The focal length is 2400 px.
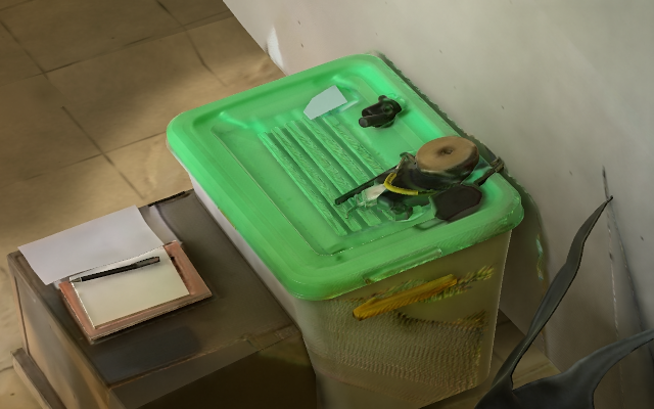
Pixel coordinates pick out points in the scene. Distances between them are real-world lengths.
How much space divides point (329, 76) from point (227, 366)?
24.12 inches

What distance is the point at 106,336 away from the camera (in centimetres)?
363.7

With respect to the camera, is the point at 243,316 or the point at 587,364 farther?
the point at 243,316

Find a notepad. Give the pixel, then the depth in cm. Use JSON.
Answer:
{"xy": [115, 306], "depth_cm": 366.6}

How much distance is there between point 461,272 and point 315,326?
0.240 m

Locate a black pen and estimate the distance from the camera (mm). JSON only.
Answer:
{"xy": [128, 267], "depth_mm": 3737}

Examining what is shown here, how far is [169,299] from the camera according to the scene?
12.041ft

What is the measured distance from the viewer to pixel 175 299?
3.670m

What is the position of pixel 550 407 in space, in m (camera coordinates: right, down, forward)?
(0.302, 0.274, 3.251)

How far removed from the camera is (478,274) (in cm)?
364.0

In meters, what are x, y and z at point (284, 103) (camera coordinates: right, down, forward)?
(-0.069, -0.163, 3.900)

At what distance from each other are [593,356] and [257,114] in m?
0.906

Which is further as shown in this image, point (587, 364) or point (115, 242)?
point (115, 242)

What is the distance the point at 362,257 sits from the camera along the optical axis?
11.598 feet

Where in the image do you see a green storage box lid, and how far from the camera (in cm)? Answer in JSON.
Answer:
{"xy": [284, 130], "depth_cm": 385.7}

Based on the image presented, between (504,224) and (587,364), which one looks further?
(504,224)

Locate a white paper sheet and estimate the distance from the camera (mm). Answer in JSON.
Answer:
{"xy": [110, 238], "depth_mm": 3827}

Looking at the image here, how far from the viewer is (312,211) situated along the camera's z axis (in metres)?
3.673

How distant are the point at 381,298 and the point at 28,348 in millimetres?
665

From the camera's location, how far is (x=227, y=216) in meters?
3.698

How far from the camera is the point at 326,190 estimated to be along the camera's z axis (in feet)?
12.122
